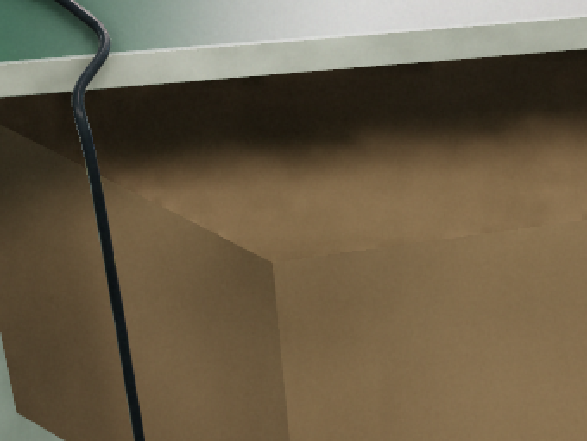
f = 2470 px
| the spot at pixel (235,286) distance from lens | 6 feet |
| the spot at pixel (548,154) z distance from camera | 6 feet |
| depth to the spot at pixel (429,317) | 6 feet |
| straight-line distance the spot at pixel (548,154) to the spot at pixel (235,286) | 1 foot |
| the spot at pixel (301,284) distance from lens | 6 feet |
| the spot at pixel (572,144) depth (from camera) | 6 feet |
| depth of the spot at pixel (282,80) | 7 feet |
